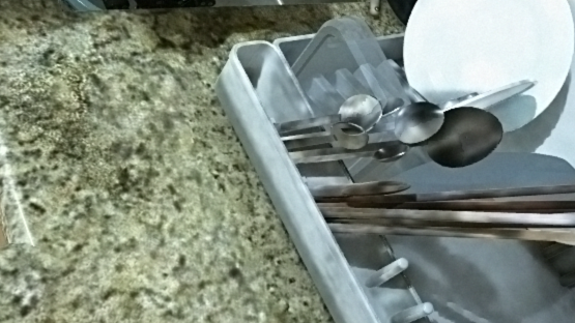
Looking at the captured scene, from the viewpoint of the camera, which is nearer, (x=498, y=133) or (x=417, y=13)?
(x=498, y=133)

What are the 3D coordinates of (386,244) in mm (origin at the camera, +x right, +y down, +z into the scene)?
(83, 69, 487)

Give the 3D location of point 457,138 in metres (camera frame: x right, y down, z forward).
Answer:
(0.120, -0.016, 0.406)

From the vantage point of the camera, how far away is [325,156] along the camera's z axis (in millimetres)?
465

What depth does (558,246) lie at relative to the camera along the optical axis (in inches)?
26.08

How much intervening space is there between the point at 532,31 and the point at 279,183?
309 millimetres

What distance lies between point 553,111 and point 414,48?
17.0cm

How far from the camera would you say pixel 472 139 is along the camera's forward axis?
39.6cm

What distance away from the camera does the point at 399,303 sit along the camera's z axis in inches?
19.23

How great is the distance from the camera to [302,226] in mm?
495

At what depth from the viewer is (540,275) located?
665 mm

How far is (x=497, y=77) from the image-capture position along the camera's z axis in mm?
607

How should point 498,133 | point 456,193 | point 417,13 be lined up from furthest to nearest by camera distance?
1. point 417,13
2. point 456,193
3. point 498,133

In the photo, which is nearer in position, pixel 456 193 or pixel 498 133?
pixel 498 133

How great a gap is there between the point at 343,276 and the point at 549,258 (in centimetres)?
34.5

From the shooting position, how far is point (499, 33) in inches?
23.71

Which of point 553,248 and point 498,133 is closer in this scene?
point 498,133

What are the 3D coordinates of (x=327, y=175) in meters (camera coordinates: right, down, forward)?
(0.036, 0.012, 0.519)

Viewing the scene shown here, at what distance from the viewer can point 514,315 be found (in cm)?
61.7

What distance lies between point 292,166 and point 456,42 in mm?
276

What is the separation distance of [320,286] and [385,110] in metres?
0.158

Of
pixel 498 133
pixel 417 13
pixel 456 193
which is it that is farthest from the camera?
pixel 417 13

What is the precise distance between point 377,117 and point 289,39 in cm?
16.4
